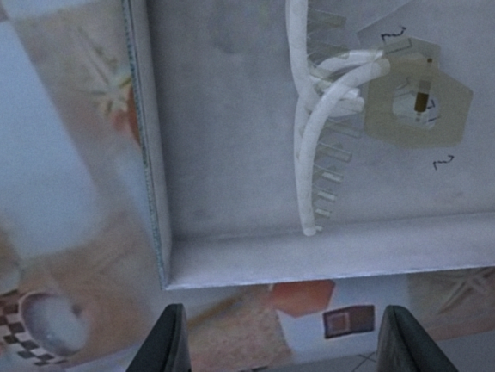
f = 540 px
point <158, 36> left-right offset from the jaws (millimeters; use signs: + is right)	-36
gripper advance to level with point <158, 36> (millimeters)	100
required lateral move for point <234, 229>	left
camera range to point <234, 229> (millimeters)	227
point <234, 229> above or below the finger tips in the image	above
